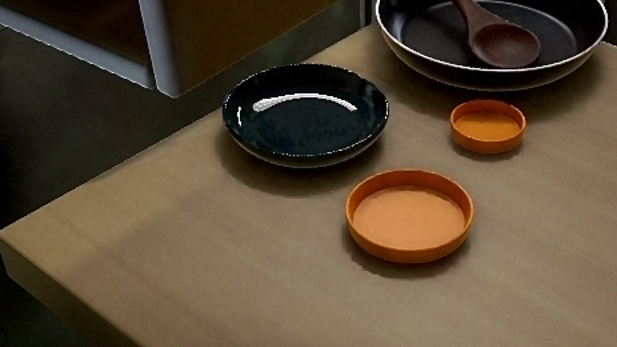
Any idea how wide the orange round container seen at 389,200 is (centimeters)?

8.7

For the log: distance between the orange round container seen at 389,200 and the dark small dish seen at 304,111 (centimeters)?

13.0

